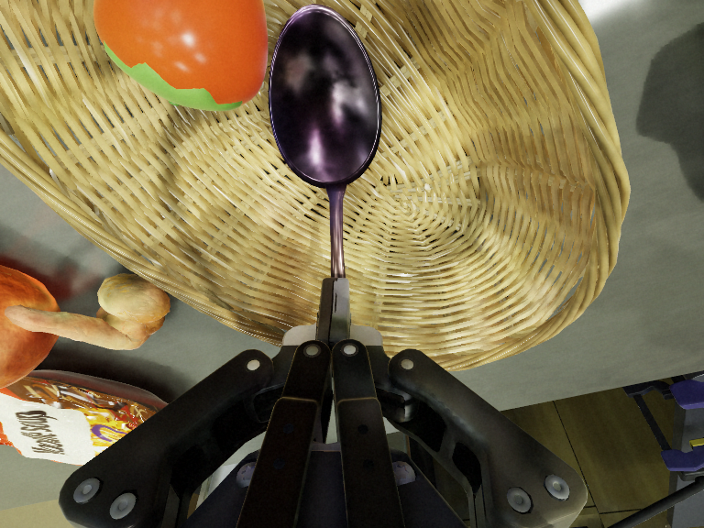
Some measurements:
range to the point at (639, 273) from gripper tips (cm) ... 19.2
the point at (4, 398) horizontal side vs hand ... left
L/R of the point at (523, 384) w.r.t. gripper ... right
fingertip approach distance the point at (523, 384) (cm) ... 7.8
